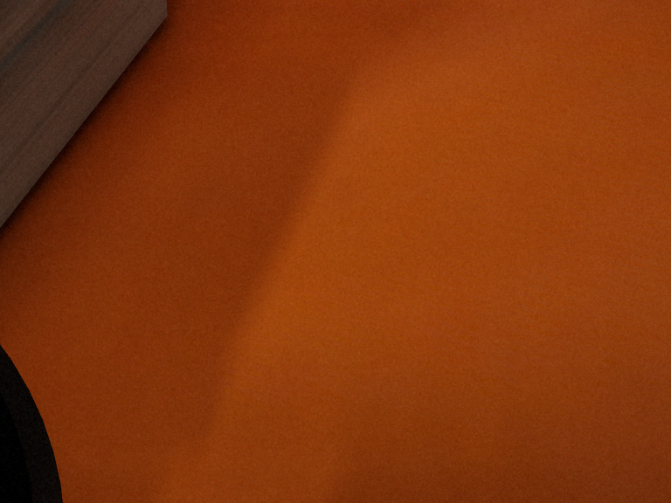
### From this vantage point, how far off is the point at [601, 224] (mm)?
Somewhere near 153 millimeters.

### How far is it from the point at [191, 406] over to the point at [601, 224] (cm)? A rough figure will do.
About 7 centimeters.

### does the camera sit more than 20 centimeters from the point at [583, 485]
no

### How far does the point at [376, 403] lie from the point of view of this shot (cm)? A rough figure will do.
Depth: 13 centimeters.

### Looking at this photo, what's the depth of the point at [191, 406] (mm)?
123 millimeters from the camera.

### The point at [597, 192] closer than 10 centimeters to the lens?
no

